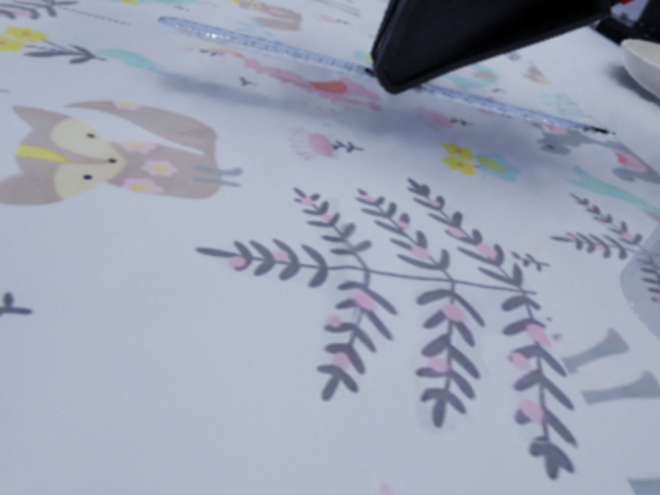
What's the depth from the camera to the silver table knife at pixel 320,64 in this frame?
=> About 200 millimetres.
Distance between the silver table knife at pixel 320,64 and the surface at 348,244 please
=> About 85 millimetres.
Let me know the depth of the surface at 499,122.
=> About 273 millimetres.
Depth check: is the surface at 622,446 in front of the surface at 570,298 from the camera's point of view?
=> Yes.
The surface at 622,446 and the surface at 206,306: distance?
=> About 95 millimetres.
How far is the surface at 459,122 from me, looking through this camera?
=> About 258 millimetres.
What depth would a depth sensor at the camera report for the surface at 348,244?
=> About 149 millimetres.
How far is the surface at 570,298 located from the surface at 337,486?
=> About 98 millimetres.
